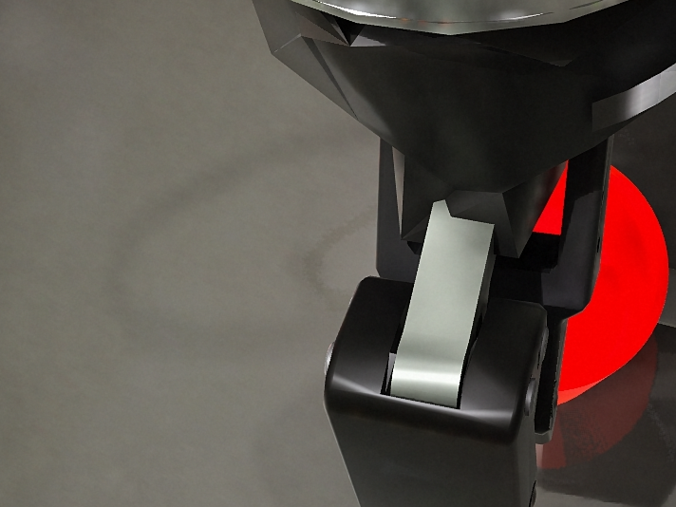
### The spot at pixel (349, 28) — depth, in inches? A rough figure will do.
8 in

### Which is the closer of the two, the spot at pixel (500, 503) or the spot at pixel (567, 127)?
the spot at pixel (567, 127)

### Has the spot at pixel (675, 302) got more than 24 in of space between it and the camera?
no

### Given 7.6 in, is the spot at pixel (610, 259) nearer the camera than that?
no

### distance the spot at pixel (610, 259) and the spot at pixel (363, 422)
I need it in inches. A rough figure will do.
8 in

### distance camera the spot at pixel (321, 67)
I need it in inches. A rough figure will do.
9 in

